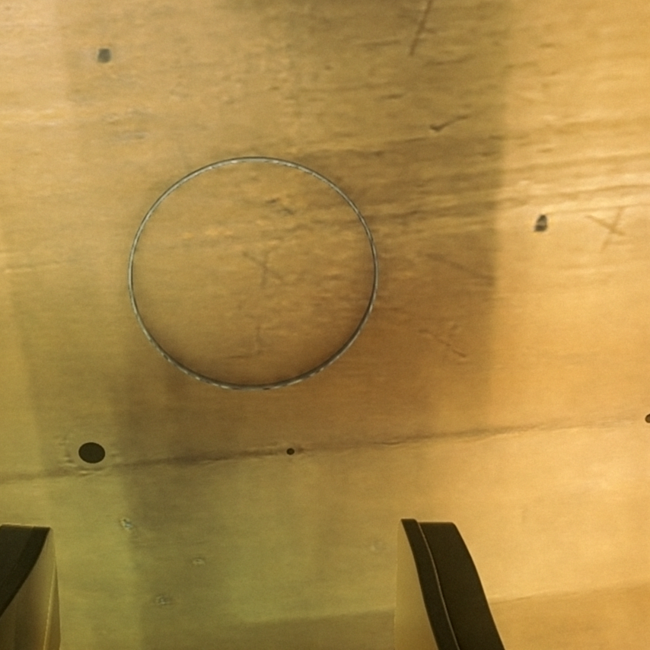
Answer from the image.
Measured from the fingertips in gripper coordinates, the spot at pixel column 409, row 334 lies 0.054 metres right, 0.012 metres down and 0.149 metres forward.
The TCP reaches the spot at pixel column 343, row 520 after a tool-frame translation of 0.035 metres right, 0.086 metres down and 0.159 metres forward.
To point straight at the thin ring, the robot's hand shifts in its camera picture up.
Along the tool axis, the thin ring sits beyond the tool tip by 0.135 metres.
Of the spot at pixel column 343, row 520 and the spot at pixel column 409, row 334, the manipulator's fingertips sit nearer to the spot at pixel column 409, row 334.
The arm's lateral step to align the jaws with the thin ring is 0.023 metres left.
